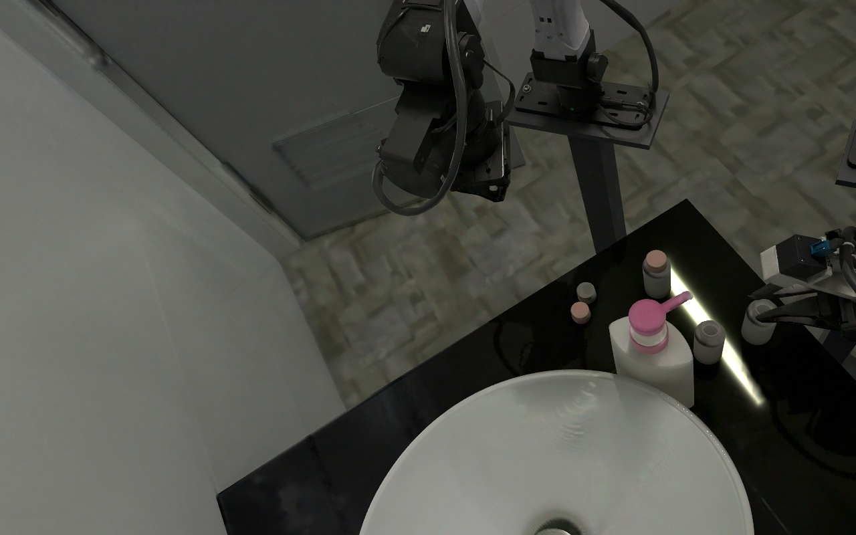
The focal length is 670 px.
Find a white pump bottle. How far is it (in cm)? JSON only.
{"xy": [649, 332], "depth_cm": 59.7}
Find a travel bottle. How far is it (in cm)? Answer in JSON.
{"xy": [705, 342], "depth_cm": 75.2}
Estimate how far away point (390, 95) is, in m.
1.574
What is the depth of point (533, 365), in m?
0.881
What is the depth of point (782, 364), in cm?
78.6
